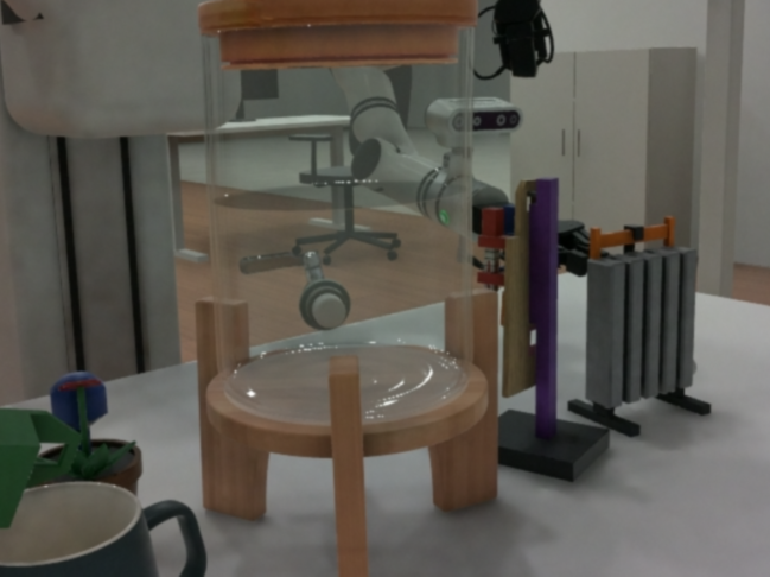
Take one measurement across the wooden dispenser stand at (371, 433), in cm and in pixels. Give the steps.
Real size ≈ 19.3 cm
Edge pixels: (200, 439), (498, 429)
Apparent size = sqrt((498 - 200)^2 + (439 - 429)^2) = 298 px
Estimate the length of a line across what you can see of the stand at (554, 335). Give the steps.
Real size ≈ 20.8 cm
Edge pixels: (554, 177), (554, 478)
Apparent size = 478 - 177 = 301 px
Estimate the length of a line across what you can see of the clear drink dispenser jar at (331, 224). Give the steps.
Real size ≈ 14.1 cm
Edge pixels: (209, 224), (472, 224)
Apparent size = 472 - 209 = 263 px
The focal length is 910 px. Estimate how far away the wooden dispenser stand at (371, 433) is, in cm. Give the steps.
Depth = focal length * real size / apparent size = 910 * 19.3 / 298 = 58.9 cm
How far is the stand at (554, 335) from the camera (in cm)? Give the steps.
Depth = focal length * real size / apparent size = 910 * 20.8 / 301 = 62.9 cm
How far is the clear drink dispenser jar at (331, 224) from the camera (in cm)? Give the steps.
Depth = focal length * real size / apparent size = 910 * 14.1 / 263 = 48.8 cm
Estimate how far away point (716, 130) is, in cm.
172.4
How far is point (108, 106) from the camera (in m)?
0.87
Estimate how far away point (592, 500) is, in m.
0.60
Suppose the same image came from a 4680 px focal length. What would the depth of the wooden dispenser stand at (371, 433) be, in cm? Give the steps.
Depth = focal length * real size / apparent size = 4680 * 19.3 / 298 = 303.1 cm
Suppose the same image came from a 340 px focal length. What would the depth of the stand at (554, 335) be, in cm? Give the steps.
Depth = focal length * real size / apparent size = 340 * 20.8 / 301 = 23.5 cm
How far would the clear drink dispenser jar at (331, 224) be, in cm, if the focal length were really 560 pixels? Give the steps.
Depth = focal length * real size / apparent size = 560 * 14.1 / 263 = 30.0 cm
